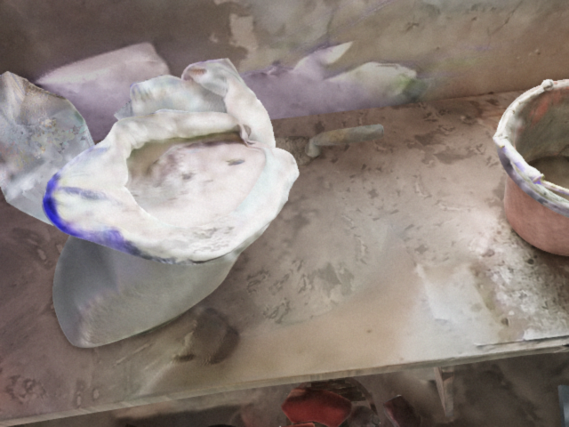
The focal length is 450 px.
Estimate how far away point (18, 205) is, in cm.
75.3
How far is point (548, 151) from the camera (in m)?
0.828
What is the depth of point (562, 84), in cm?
74.3
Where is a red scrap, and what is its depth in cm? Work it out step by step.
Position in the image: (320, 408)
Edge pixels: (282, 403), (351, 410)
Size in pixels = sqrt((351 - 282)^2 + (410 - 403)^2) = 69 px
Actual size: about 20.1 cm
Distance = focal length * actual size / size in pixels = 450 * 20.1 / 69 = 131.1 cm
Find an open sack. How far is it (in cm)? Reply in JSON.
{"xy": [174, 245], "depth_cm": 56.0}
